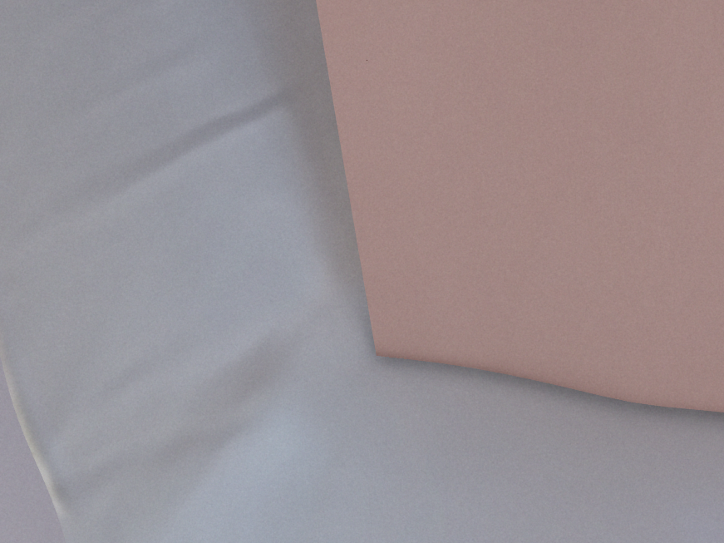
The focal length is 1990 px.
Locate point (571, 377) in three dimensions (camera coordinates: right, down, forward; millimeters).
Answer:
(101, 51, 961)

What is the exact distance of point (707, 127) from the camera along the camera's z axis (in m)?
0.722

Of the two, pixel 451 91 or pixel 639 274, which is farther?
pixel 639 274

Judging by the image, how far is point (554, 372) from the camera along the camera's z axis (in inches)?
37.83

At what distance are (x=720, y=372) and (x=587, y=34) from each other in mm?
280

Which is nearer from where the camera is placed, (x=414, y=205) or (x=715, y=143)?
(x=715, y=143)

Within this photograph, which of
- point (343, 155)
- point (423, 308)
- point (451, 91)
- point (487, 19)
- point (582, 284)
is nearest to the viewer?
point (487, 19)

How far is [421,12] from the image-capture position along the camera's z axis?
70.3 centimetres

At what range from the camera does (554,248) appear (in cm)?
84.2

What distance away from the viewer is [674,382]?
93.7 centimetres

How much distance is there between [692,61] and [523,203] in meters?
0.145

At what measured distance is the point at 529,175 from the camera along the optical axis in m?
0.791

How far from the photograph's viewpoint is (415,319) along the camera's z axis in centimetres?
94.4

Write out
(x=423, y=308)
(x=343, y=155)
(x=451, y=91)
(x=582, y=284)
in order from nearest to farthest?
(x=451, y=91), (x=343, y=155), (x=582, y=284), (x=423, y=308)

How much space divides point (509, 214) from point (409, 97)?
91mm

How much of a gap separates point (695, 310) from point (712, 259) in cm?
5.1

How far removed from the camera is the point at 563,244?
836 mm

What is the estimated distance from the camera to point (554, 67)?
0.713 metres

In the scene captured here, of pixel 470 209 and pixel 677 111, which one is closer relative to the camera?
pixel 677 111

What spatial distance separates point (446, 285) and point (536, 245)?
0.071 meters

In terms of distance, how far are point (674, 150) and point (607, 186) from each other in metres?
0.045

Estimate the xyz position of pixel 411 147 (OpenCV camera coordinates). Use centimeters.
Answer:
(2.0, -4.9, 79.3)

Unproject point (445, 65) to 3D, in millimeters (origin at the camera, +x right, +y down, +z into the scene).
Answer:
(31, -76, 731)
